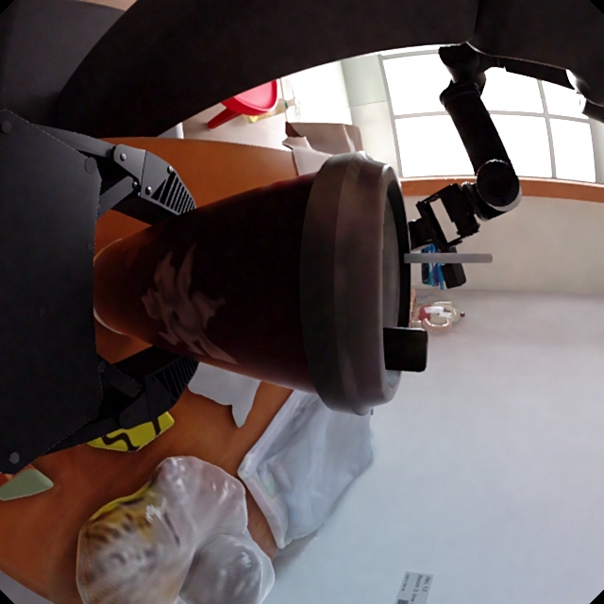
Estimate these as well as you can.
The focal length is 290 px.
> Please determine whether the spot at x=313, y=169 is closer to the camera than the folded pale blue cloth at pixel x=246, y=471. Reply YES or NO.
NO
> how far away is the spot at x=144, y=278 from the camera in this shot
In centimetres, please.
approx. 10.3 cm
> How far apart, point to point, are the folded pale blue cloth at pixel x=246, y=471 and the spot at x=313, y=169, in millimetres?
approx. 448 mm
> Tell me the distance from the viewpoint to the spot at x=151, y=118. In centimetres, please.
approx. 30.9 cm
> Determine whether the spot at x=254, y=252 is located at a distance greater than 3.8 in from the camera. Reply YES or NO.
NO
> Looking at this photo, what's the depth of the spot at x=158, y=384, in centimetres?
approx. 11.7 cm
